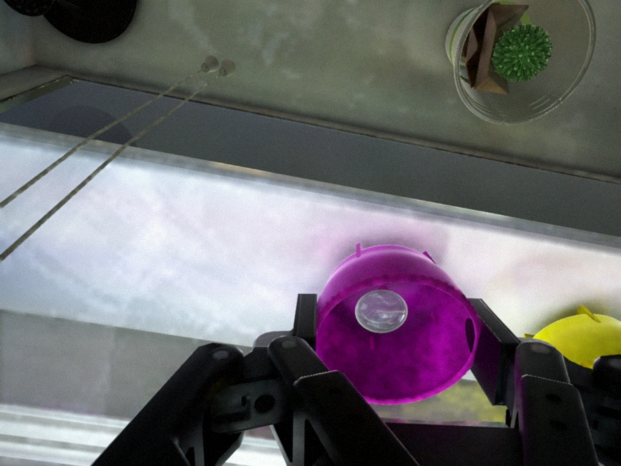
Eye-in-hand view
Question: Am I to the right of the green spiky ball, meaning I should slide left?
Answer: nope

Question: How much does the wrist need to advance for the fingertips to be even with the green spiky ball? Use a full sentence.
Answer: Moving straight along its axis, the tool tip reaches the level of the green spiky ball after 173 mm.

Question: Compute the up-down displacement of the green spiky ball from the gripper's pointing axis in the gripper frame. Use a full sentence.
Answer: In the tool frame, the up-or-down offset from the tool line to the green spiky ball is 116 mm up.

